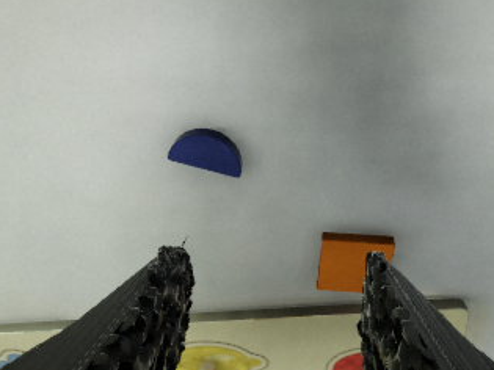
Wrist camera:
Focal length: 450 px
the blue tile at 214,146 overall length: 2.1 cm
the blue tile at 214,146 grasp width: 1.3 cm
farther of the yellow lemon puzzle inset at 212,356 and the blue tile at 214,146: the yellow lemon puzzle inset
